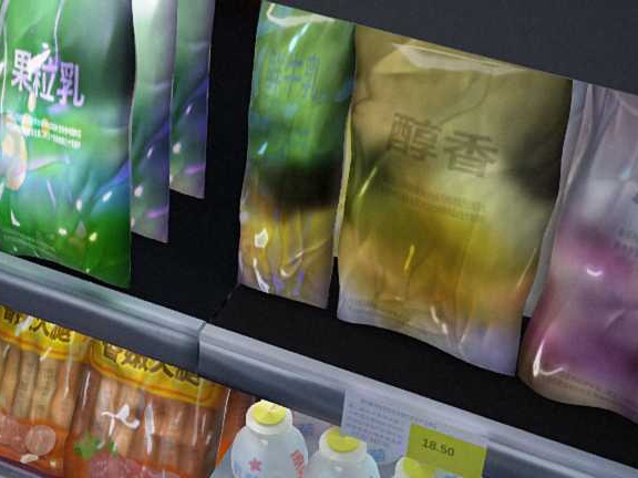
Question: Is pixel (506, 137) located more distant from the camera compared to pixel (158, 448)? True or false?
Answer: false

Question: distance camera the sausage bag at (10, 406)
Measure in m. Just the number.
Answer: 1.114

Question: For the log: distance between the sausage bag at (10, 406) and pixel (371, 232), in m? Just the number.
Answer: 0.385

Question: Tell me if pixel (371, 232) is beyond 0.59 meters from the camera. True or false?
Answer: true

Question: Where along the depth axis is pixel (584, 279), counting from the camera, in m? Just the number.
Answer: 0.836

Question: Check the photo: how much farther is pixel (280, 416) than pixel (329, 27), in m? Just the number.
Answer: 0.206

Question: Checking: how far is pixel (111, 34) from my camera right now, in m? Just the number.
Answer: 0.858

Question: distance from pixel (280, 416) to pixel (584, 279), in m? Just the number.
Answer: 0.298

